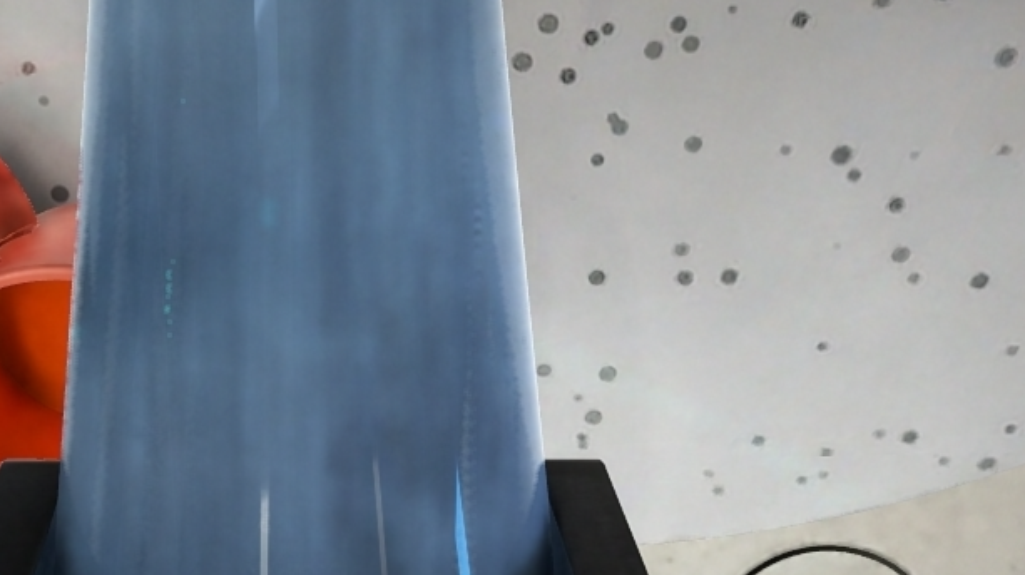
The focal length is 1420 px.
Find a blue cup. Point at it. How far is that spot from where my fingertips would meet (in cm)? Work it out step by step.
Where the fingertips would meet: at (309, 521), depth ~ 14.5 cm
Blue cup: at (311, 321), depth ~ 11.2 cm
Forward = object depth - fingertip depth = 11.2 - 14.5 = -3.3 cm
Right of the fingertips ~ 0.1 cm
Down from the fingertips ~ -1.7 cm
Straight-line distance = sqrt(forward**2 + right**2 + down**2) = sqrt((-3.3)**2 + 0.1**2 + (-1.7)**2) = 3.7 cm
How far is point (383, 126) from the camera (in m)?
0.115
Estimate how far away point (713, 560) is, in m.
1.002
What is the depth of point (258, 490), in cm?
11.1
